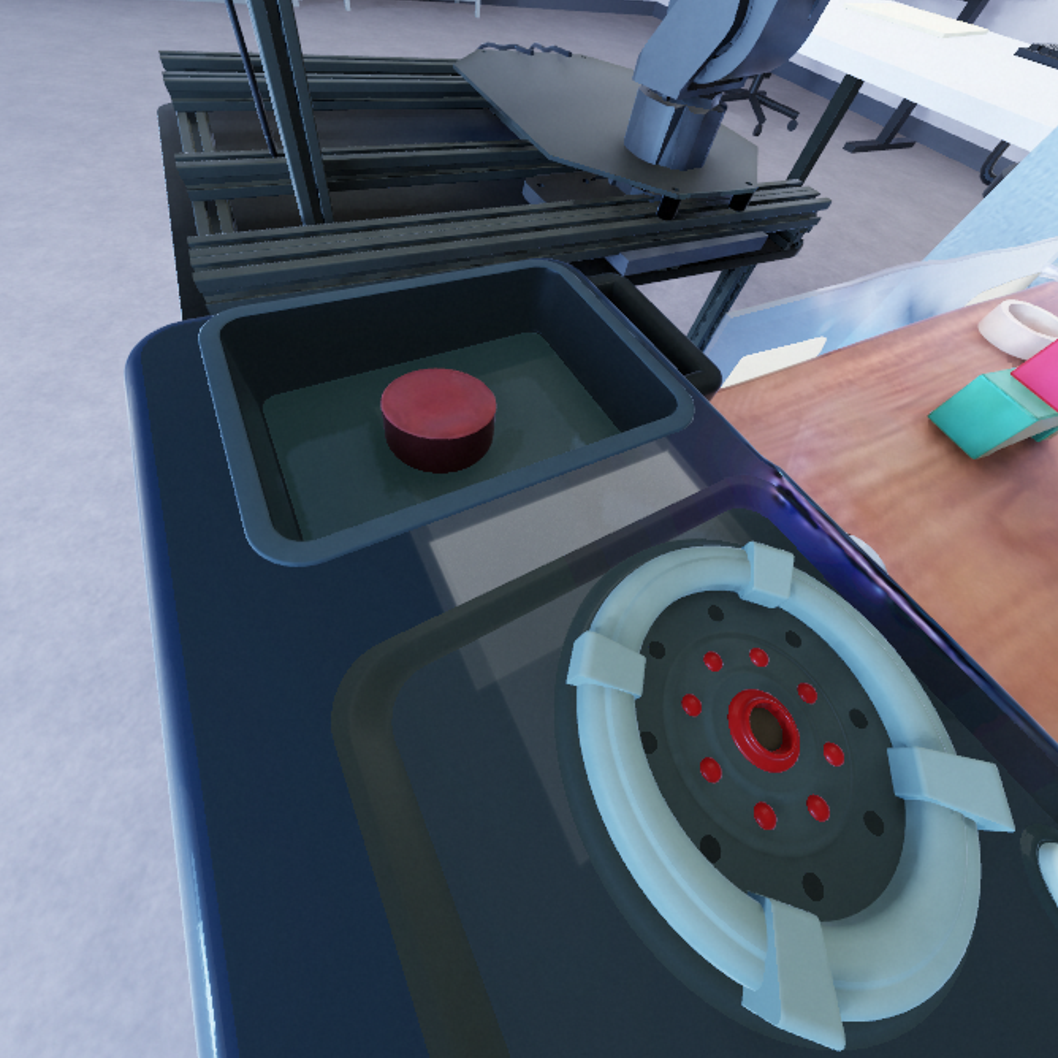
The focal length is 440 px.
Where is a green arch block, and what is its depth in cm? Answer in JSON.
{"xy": [1008, 415], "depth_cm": 20.3}
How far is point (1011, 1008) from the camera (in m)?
0.078
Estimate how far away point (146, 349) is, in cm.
13.7
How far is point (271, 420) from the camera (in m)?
0.170
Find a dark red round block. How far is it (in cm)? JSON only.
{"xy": [437, 426], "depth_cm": 15.0}
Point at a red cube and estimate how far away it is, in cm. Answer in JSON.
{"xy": [1057, 372], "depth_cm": 19.6}
